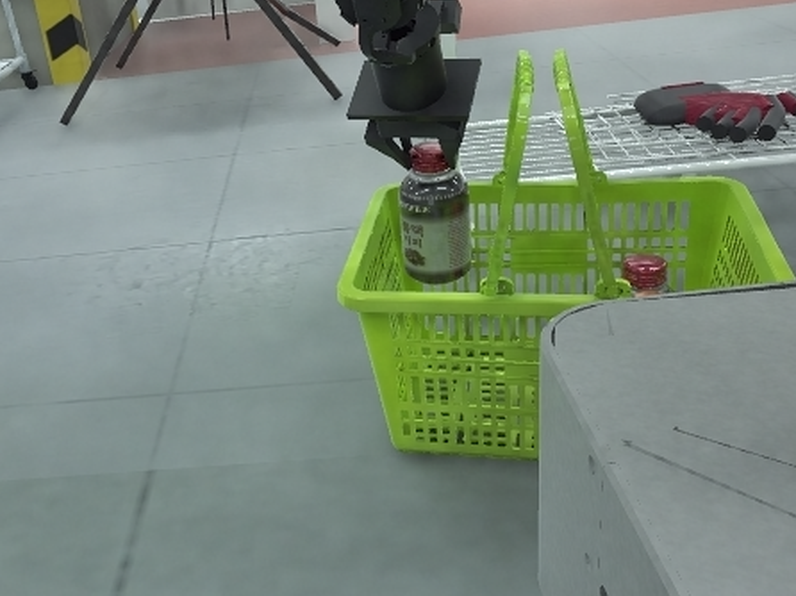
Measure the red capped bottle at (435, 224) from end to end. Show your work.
Real size ≈ 10.8 cm
Edges: (432, 173), (440, 285)
Size in the image = sqrt((440 - 432)^2 + (285 - 173)^2) = 112 px
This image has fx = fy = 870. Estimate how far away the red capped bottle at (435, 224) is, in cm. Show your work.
Distance = focal length * real size / size in the image = 870 * 10.8 / 112 = 83.9 cm
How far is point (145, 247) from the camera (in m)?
1.31
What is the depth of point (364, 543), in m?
0.71
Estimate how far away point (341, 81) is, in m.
2.06
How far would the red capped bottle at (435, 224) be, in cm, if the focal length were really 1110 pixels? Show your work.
Distance = focal length * real size / size in the image = 1110 * 10.8 / 112 = 107.0 cm
